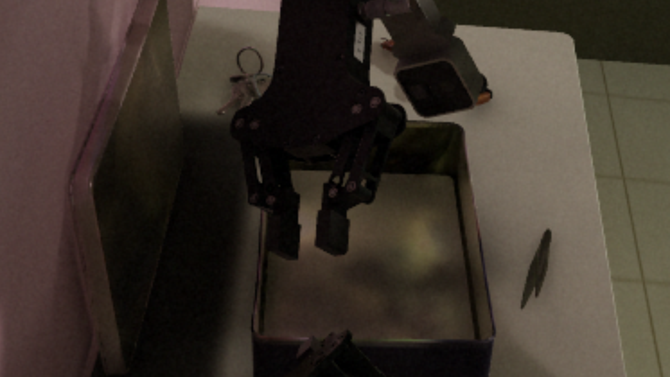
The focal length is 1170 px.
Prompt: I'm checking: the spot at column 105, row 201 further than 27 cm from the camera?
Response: Yes.

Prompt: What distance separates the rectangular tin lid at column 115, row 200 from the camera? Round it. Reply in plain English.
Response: 65 cm from the camera.

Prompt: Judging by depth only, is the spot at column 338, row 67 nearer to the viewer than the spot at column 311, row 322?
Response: Yes.

